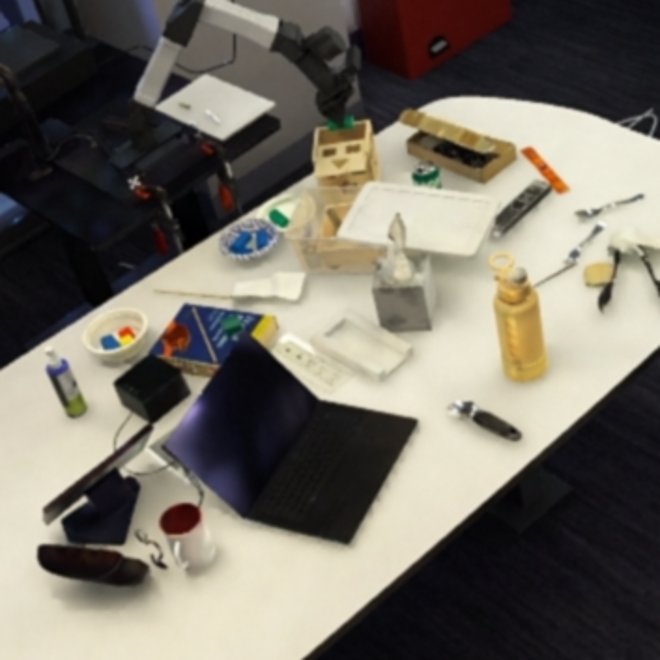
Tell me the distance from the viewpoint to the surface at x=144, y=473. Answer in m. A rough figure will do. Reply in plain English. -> Somewhere near 2.8 m.
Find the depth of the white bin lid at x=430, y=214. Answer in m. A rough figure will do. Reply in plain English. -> That's 3.1 m.
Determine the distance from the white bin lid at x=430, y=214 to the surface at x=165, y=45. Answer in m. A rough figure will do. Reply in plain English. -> It's about 0.7 m.
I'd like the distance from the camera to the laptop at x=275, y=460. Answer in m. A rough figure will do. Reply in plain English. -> Its depth is about 2.8 m.
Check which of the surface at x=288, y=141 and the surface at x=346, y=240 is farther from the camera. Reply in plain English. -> The surface at x=288, y=141 is more distant.
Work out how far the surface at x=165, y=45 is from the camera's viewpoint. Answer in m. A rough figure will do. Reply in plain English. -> Around 3.3 m.
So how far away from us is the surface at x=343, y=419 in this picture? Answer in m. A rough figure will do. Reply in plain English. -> About 2.8 m.
